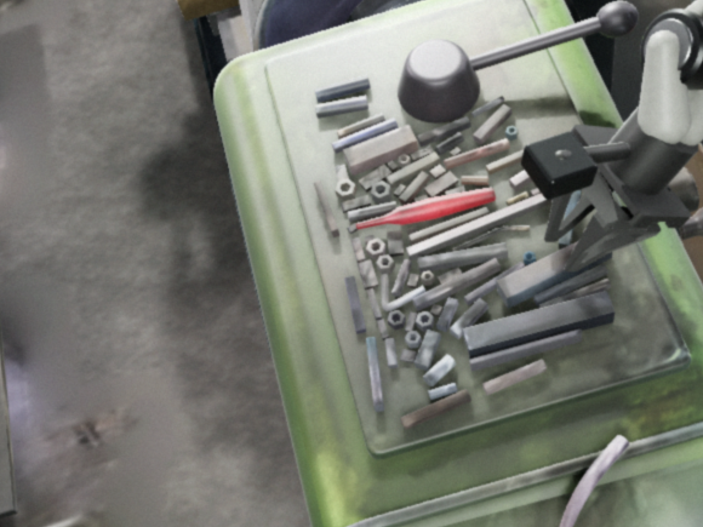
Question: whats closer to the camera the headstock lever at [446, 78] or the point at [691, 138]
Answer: point at [691, 138]

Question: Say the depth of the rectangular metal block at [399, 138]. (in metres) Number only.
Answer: 1.048

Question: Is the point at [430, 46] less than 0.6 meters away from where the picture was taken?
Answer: no

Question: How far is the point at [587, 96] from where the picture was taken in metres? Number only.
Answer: 1.074

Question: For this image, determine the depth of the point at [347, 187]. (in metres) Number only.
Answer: 1.045

